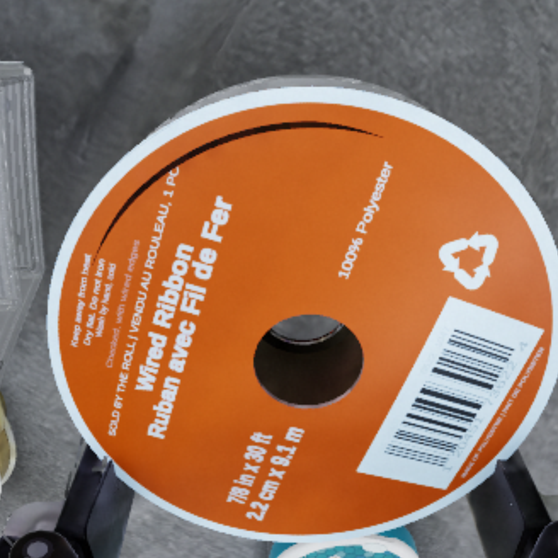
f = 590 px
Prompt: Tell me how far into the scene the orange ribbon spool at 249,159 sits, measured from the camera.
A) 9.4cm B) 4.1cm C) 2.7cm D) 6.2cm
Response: A

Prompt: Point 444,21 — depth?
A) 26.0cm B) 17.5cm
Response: B

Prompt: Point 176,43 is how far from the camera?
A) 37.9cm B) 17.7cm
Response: B

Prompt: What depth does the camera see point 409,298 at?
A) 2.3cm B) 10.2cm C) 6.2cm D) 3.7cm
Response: B

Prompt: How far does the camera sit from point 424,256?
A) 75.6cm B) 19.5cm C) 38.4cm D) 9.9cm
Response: D

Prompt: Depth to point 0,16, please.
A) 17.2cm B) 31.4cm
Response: A

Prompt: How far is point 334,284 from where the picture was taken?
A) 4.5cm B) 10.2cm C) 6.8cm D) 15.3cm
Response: B

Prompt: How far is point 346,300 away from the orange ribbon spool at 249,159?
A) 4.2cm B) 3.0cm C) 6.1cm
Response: B

